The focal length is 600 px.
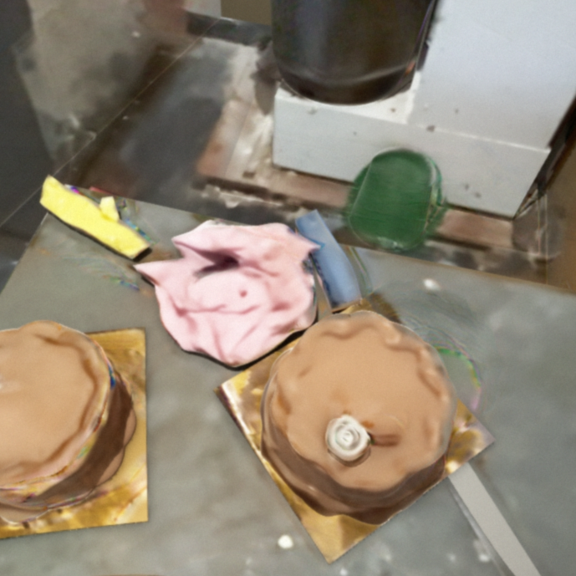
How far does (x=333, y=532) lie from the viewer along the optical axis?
1.486 feet

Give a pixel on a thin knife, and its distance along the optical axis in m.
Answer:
[520,562], 0.452 m

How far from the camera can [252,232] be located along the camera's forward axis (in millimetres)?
556

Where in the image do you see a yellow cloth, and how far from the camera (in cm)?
(68, 205), 59.9 cm

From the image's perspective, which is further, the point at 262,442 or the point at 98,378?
the point at 262,442

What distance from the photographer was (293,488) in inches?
18.36

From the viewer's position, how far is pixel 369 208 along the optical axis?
1.64 metres

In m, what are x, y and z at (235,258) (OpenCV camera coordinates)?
(-0.049, -0.027, 0.565)

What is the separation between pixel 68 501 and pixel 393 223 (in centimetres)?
130.7

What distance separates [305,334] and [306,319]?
0.242 feet

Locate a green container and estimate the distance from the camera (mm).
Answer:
(396, 199), 1566 mm

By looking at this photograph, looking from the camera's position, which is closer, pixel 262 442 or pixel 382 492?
pixel 382 492

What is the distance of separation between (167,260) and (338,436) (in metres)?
0.25

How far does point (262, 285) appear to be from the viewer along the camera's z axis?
1.771 ft

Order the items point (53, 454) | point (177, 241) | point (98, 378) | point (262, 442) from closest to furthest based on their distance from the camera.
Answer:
point (53, 454), point (98, 378), point (262, 442), point (177, 241)

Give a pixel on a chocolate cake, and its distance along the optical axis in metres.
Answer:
[355, 424], 0.418 metres

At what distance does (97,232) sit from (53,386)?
185 millimetres

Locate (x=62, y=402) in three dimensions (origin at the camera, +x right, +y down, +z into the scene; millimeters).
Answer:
(-166, 84, 440)

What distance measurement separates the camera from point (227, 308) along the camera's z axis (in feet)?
1.75

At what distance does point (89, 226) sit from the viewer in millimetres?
584

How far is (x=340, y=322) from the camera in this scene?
47.0 cm

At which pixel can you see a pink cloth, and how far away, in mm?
[224, 314], 529 mm
